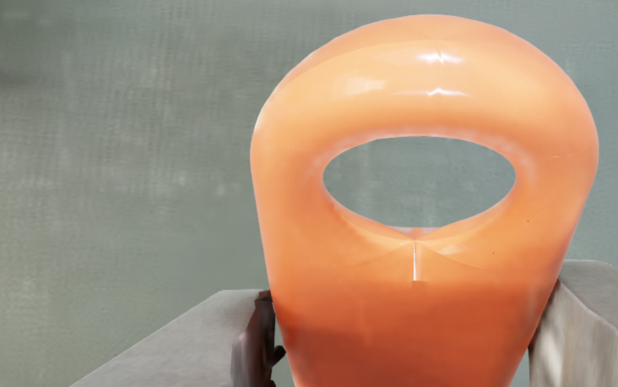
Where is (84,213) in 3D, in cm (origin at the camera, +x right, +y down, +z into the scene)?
(-7.9, 0.7, 36.9)

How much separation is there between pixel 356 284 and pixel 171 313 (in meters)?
0.28

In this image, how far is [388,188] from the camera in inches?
14.49

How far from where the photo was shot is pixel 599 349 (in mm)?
78

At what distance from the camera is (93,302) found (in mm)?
361

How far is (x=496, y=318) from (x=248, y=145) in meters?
0.29

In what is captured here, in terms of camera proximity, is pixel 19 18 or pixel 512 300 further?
pixel 19 18

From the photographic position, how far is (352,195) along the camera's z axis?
0.37 metres

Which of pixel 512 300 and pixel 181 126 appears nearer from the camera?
pixel 512 300

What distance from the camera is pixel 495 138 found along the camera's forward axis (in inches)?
2.66

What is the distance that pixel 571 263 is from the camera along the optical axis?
0.09 metres

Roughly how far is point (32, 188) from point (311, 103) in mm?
319

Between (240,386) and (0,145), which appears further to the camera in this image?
(0,145)

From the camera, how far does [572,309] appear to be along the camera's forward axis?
8.4cm

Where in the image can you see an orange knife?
[420, 356]

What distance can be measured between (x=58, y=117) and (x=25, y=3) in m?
0.05

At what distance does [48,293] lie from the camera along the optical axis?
36.2 centimetres

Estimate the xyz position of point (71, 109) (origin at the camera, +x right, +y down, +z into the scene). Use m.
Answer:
(-0.086, -0.031, 0.378)
